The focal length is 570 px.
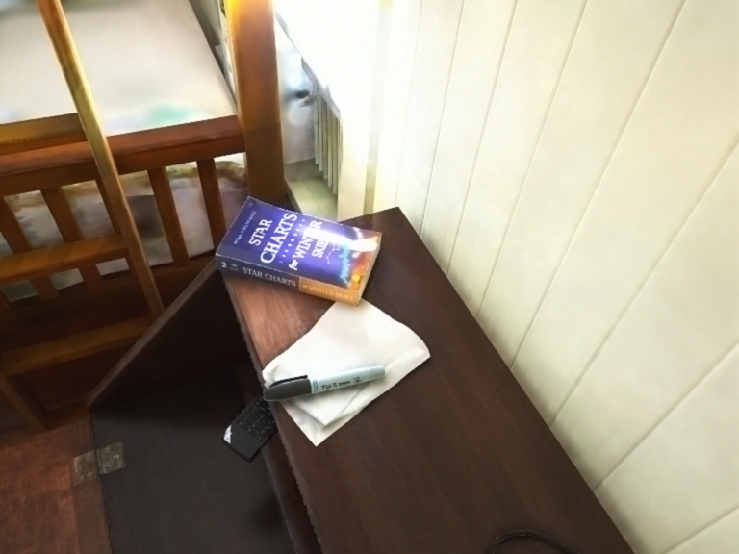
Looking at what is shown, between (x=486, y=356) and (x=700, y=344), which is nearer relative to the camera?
(x=700, y=344)

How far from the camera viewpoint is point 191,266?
1.409 m

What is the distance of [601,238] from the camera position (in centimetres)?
50.6

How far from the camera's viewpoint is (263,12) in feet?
3.342

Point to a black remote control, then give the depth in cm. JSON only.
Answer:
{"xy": [249, 422], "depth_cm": 70.8}

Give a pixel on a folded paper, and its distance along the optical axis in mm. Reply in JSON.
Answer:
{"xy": [318, 354], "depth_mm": 666}

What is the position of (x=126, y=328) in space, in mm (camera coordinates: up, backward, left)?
(-127, -1412, 601)

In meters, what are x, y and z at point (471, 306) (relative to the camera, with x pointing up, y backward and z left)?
(-0.040, -0.772, -0.137)

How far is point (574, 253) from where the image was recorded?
545 mm

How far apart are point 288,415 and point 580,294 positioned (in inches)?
12.89

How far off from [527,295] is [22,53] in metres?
1.490

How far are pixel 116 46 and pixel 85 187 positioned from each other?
0.555 metres

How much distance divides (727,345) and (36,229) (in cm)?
126.1

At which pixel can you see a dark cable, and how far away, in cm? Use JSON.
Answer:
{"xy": [515, 532], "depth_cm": 54.5}

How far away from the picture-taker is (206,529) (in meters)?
0.777

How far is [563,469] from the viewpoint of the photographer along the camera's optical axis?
597mm

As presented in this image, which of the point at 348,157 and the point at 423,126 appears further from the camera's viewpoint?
the point at 348,157

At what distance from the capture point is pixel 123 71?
1.446m

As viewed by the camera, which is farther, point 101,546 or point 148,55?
point 148,55

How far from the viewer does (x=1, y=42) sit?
4.944 ft
